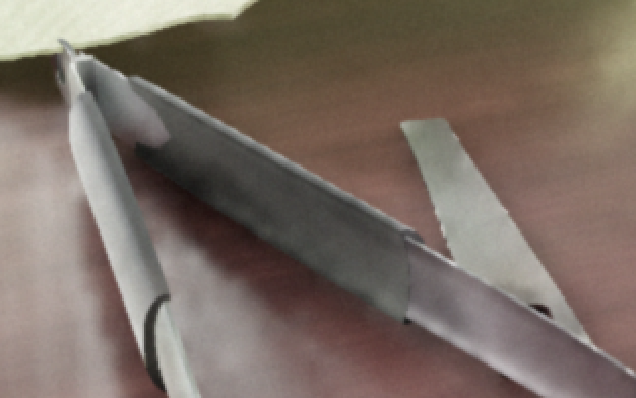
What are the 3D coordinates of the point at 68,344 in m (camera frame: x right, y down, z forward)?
(-0.053, 0.031, 0.428)

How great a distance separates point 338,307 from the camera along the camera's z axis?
0.439 m

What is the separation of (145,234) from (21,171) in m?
0.103

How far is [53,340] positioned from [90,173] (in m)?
0.050

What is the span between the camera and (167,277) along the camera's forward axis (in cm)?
45.5

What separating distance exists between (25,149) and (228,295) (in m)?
0.103

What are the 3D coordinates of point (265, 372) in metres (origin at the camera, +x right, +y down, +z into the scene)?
(-0.011, 0.035, 0.414)

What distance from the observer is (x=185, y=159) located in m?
0.495

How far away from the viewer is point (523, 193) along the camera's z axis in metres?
0.489

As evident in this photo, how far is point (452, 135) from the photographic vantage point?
51.8 cm

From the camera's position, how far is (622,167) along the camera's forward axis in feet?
1.644

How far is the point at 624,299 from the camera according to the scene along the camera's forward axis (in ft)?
1.435

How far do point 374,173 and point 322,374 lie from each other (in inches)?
3.98

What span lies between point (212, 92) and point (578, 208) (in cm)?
12.3

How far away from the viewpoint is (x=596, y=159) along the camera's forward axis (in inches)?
19.93

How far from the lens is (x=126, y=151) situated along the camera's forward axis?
1.714 feet

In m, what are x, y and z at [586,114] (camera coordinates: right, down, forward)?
(0.070, -0.022, 0.533)
